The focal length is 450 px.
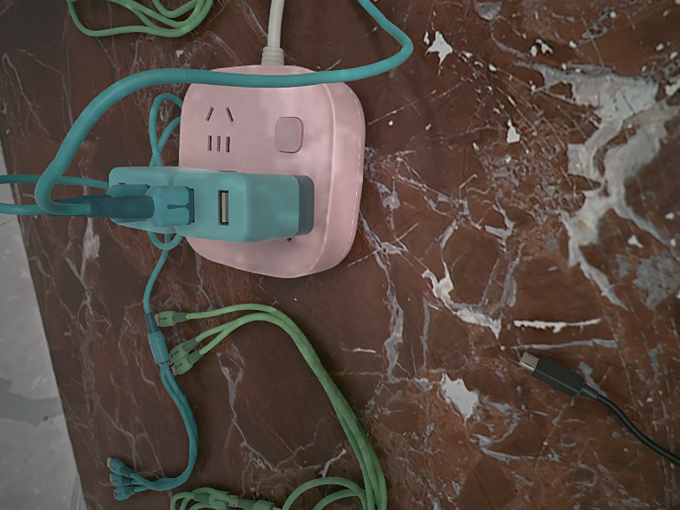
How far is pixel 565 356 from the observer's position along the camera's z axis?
0.186 meters

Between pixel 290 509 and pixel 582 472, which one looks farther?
pixel 290 509

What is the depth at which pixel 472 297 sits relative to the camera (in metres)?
0.203

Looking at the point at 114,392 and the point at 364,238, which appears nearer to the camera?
the point at 364,238

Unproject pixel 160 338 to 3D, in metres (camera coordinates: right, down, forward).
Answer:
(-0.117, 0.055, 0.297)

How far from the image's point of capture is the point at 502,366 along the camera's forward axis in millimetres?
200

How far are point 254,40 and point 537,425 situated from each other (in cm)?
23.7

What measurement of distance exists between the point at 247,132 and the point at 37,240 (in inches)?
11.00

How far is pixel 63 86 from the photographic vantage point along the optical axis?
0.343 meters

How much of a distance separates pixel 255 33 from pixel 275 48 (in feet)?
0.131

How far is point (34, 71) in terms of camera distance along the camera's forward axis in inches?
14.20

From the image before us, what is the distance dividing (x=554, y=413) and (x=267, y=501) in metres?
0.189

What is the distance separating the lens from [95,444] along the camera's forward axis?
384mm

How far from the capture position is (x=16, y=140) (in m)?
0.387

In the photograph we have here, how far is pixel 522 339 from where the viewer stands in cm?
19.4

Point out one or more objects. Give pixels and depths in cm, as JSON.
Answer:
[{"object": "black usb cable", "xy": [541, 367], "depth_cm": 18.3}, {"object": "larger teal plug", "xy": [199, 213], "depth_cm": 17.5}, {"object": "white power strip cord", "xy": [279, 4], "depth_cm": 21.4}, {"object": "green cables", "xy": [211, 495], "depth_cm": 30.4}, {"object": "green cable", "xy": [206, 6], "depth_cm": 25.2}, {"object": "teal cable", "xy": [62, 158], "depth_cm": 11.2}]

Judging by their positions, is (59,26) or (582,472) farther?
(59,26)

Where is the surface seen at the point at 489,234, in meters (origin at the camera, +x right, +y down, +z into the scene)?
(0.064, -0.009, 0.195)
